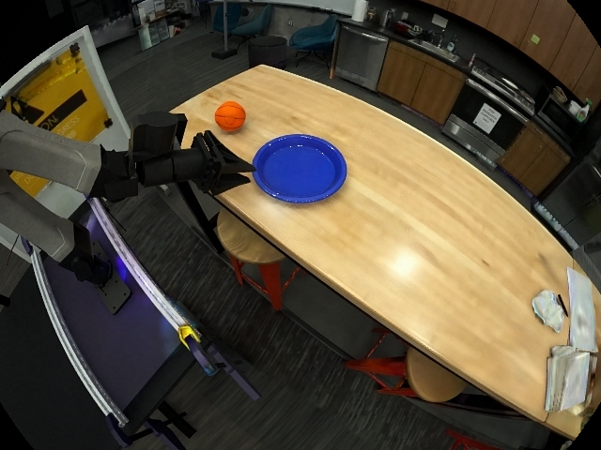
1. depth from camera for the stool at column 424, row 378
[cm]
approximately 58.4 centimetres
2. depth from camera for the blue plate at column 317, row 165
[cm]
approximately 57.3 centimetres
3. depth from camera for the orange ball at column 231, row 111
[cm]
approximately 56.9 centimetres
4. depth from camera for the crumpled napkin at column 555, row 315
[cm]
approximately 33.9 centimetres
